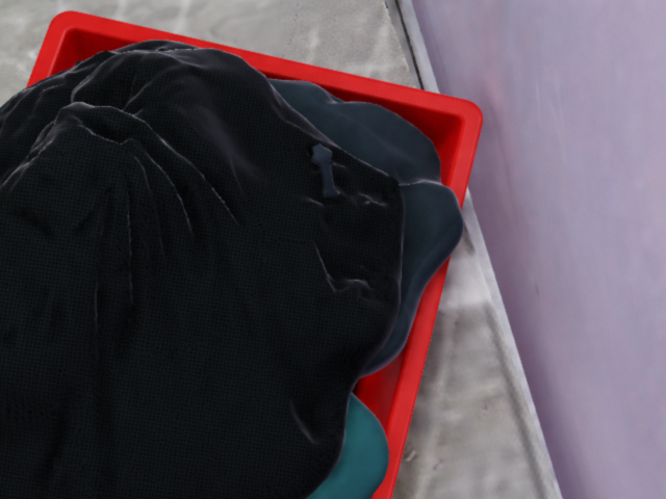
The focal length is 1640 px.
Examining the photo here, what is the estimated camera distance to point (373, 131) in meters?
1.034

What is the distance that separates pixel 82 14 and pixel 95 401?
0.980 feet

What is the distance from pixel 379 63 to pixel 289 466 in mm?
360

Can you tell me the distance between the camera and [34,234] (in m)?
0.896

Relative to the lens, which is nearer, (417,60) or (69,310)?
(69,310)

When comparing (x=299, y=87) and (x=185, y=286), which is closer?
(x=185, y=286)

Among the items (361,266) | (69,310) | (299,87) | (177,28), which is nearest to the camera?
(69,310)

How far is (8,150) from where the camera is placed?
1.002m

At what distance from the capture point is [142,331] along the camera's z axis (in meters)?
0.916

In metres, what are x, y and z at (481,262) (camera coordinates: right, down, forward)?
(0.101, 0.009, 1.113)

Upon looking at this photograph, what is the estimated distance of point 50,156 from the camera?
35.39 inches

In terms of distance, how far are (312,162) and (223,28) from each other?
21.8 cm

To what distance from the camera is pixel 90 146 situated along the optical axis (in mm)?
909

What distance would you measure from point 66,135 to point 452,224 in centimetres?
24.1

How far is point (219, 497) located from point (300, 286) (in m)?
0.128

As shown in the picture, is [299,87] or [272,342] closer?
[272,342]

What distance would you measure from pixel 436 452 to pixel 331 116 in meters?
0.224

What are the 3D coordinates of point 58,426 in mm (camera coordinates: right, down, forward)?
(-151, 98, 902)

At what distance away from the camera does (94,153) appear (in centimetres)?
90.7

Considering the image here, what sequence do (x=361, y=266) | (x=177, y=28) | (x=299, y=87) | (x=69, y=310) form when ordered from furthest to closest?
(x=177, y=28) > (x=299, y=87) > (x=361, y=266) > (x=69, y=310)

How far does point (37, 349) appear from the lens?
2.911 ft

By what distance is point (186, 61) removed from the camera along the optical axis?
99.5 cm

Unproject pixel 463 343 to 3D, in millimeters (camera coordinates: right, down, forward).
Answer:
(86, 62, 1075)
